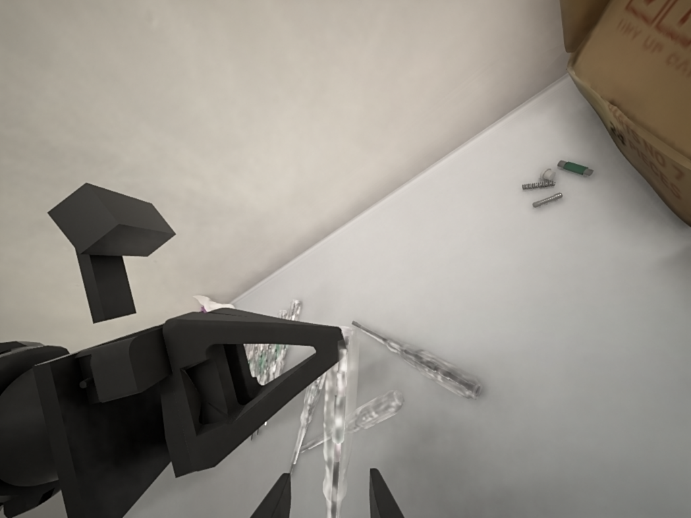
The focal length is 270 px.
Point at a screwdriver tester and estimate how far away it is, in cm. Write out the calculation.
Location: (334, 460)
Endpoints: (323, 421), (354, 423)
Span in pixels = √((354 - 323)² + (423 - 421)²) = 31 px
Real span ≈ 1.6 cm
Distance from the camera = focal length × real span / span in pixels = 270 × 1.6 / 31 = 13.9 cm
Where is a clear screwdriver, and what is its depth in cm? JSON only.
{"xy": [366, 411], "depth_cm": 24.2}
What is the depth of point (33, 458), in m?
0.113
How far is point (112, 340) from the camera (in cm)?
11.6
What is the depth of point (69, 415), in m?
0.093
